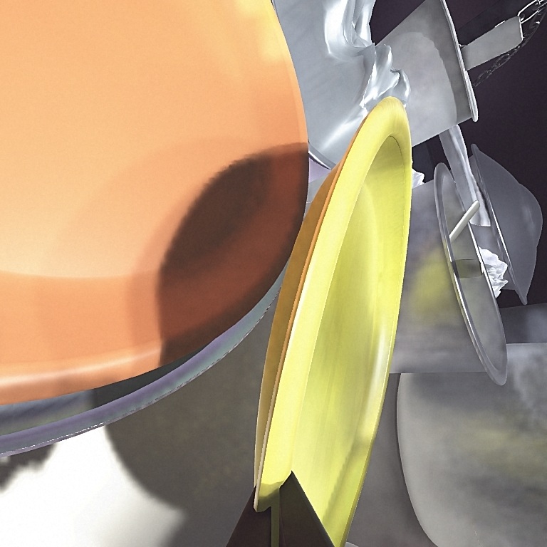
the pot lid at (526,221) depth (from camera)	0.612 metres
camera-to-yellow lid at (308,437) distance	0.117 metres
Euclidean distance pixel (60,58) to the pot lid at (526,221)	0.825 metres
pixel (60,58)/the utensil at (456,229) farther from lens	the utensil at (456,229)
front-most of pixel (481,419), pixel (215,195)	pixel (215,195)
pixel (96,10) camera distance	0.104 metres
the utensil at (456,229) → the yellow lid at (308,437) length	0.410 metres
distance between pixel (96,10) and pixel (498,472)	0.500 metres
